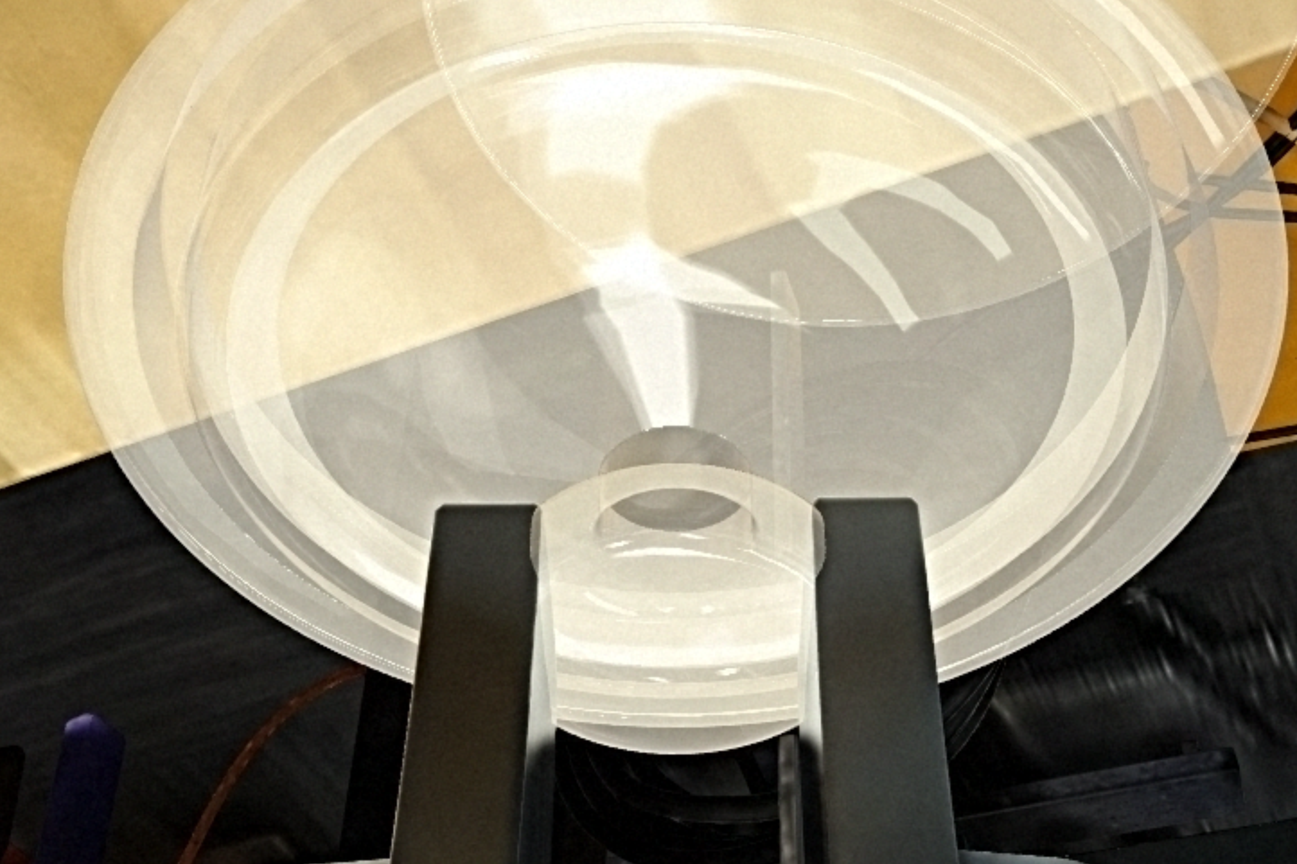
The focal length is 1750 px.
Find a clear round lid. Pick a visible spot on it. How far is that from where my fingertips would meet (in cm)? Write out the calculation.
Where the fingertips would meet: at (674, 597), depth ≈ 12.6 cm
Clear round lid: at (961, 117), depth ≈ 11.4 cm
Forward = object depth - fingertip depth = 11.4 - 12.6 = -1.2 cm
Right of the fingertips ≈ 1.9 cm
Down from the fingertips ≈ -3.3 cm
Straight-line distance = √(forward² + right² + down²) = √((-1.2)² + 1.9² + (-3.3)²) = 4.0 cm
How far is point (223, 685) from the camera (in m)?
1.575
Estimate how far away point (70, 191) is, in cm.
30.3
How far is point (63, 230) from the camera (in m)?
0.309
